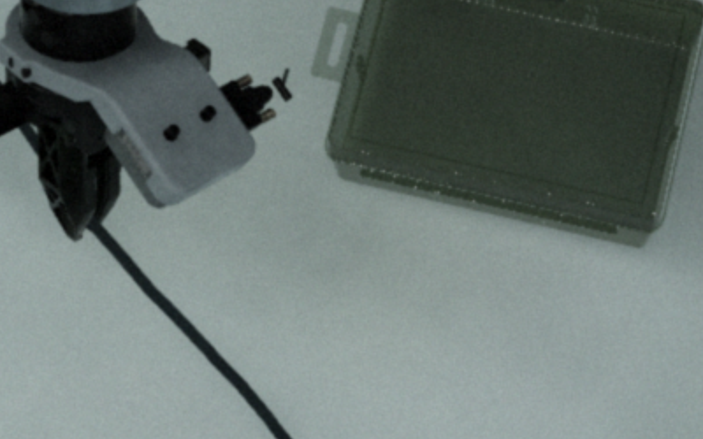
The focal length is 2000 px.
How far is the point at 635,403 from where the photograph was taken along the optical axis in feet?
3.144

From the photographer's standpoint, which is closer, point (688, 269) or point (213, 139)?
point (213, 139)

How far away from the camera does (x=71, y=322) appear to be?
98.2cm

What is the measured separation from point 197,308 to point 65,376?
0.072 meters

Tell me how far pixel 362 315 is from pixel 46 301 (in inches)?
6.15

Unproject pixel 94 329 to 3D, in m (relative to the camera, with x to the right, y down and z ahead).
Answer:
(-0.126, 0.054, 0.980)

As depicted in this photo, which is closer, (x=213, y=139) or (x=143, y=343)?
(x=213, y=139)

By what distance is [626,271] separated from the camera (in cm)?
97.6

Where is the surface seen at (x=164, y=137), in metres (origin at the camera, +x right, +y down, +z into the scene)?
(-0.077, -0.033, 0.818)

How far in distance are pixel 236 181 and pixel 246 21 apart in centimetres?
8.5

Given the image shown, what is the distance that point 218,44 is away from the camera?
40.05 inches

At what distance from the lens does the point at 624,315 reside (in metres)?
0.970

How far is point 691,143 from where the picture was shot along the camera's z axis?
0.992 meters

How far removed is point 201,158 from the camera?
2.696 ft

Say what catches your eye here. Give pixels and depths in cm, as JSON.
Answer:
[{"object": "translucent green plastic box", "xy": [552, 86], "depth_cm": 93.9}]

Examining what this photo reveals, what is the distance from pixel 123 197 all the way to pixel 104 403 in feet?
0.341

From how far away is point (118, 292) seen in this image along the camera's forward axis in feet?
3.230
